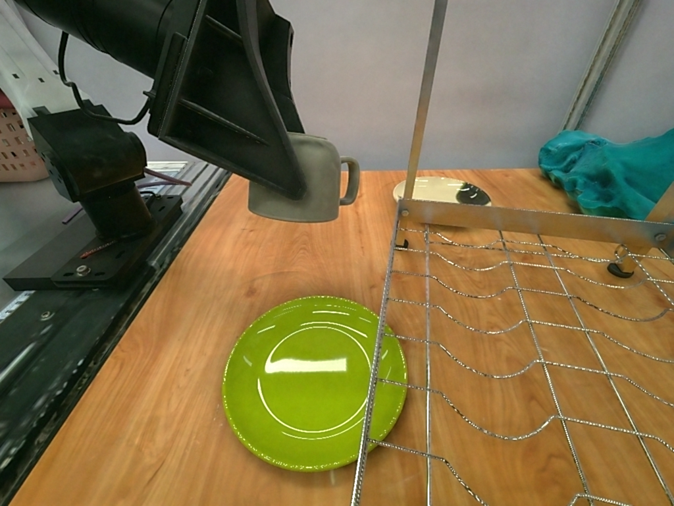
Operator: Is the distance from the camera to the point at (337, 53) smaller than the distance from the camera to the silver metal dish rack at (539, 223)?
Robot: no
Operator: Is the point at (492, 19) in front of the point at (131, 189), as seen from the camera?
Robot: no
Operator: Depth-wise, the point at (189, 474) or the point at (297, 294): which comes first?
Robot: the point at (189, 474)
Operator: Distance between the point at (189, 474) and the silver metal dish rack at (539, 223) please
In metres, please.
Robot: 0.394 m
Operator: the camera and the point at (510, 41) more than 0.28 m apart?
Robot: yes
Operator: Distance of the point at (492, 19) relative to the point at (131, 189)? In metres, please.
Robot: 0.643 m
Operator: Range to the point at (263, 307)? In metres, please.
Robot: 0.317 m
